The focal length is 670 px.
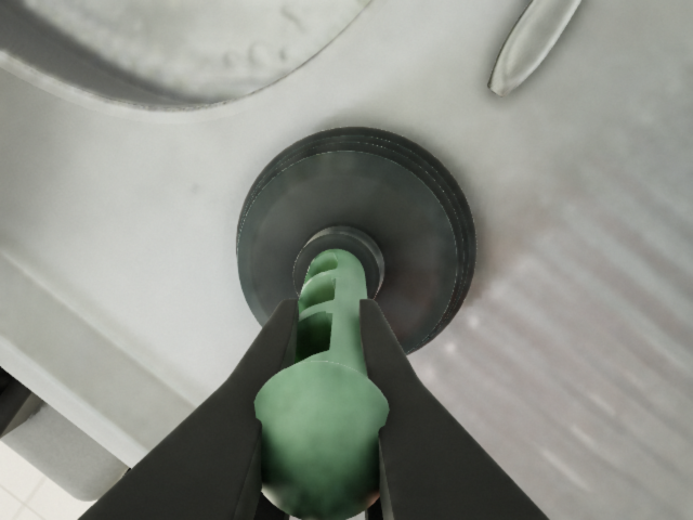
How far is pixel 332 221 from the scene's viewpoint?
0.218 m

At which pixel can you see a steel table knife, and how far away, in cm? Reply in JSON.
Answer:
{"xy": [536, 21], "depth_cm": 24.9}

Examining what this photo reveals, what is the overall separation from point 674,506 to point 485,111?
7.11 inches

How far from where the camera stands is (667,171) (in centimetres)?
25.7

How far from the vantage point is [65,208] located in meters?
0.283

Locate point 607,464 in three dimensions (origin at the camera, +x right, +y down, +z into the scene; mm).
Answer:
(109, 85, 277)

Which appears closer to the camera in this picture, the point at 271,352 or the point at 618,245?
the point at 271,352

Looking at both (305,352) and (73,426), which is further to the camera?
(73,426)

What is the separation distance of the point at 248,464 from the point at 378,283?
0.125 meters

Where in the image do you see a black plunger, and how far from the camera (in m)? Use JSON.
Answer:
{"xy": [348, 219], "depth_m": 0.218}

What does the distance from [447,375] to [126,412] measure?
0.136 metres

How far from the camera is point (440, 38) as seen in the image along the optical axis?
10.14 inches

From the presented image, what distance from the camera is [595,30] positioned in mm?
251

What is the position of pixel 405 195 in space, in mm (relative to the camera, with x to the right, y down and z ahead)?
(19, -21, 218)

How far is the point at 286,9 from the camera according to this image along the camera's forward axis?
0.359 m

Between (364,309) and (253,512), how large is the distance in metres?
0.049

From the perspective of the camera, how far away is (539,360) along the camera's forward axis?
0.273 m

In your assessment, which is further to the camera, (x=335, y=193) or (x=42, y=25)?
(x=42, y=25)

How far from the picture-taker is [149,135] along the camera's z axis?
0.275 meters
